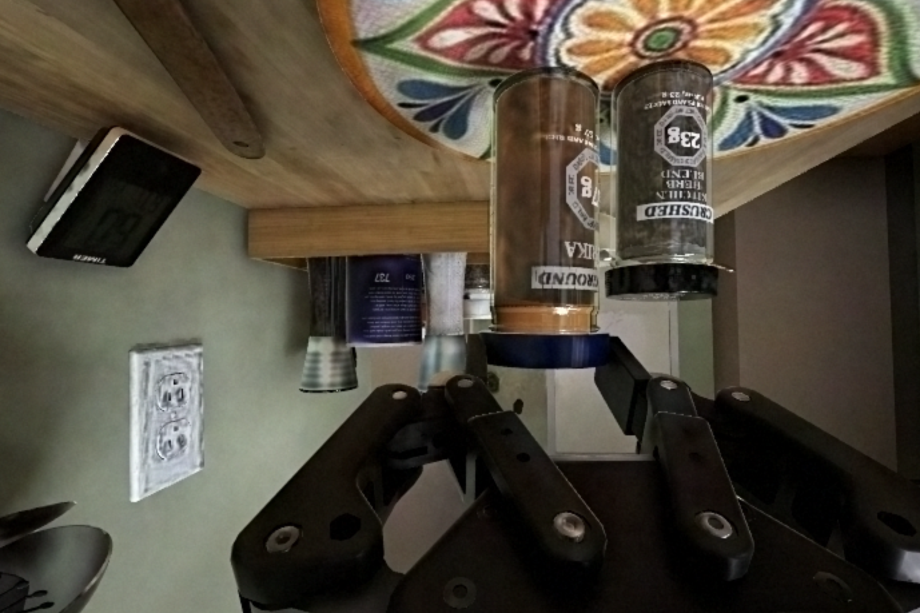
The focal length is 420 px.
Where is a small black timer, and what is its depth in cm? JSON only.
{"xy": [119, 183], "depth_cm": 25.4}
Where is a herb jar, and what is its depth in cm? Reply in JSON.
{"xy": [680, 134], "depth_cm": 18.2}
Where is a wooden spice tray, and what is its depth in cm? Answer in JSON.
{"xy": [430, 235], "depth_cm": 42.6}
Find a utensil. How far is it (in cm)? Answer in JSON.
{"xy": [10, 528], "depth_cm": 18.2}
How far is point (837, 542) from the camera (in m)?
0.087
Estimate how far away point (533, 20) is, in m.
0.161
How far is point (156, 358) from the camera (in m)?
0.331
